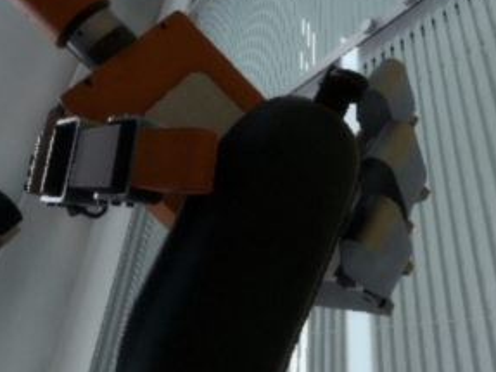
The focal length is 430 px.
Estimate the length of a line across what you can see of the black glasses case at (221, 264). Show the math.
Physical size: about 7.2 cm
Opposite edges: (162, 241), (314, 302)
Size in pixels = sqrt((314 - 162)^2 + (302 - 241)^2) = 164 px
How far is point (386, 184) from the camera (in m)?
0.206
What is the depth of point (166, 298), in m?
0.169
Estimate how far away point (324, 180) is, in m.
0.172
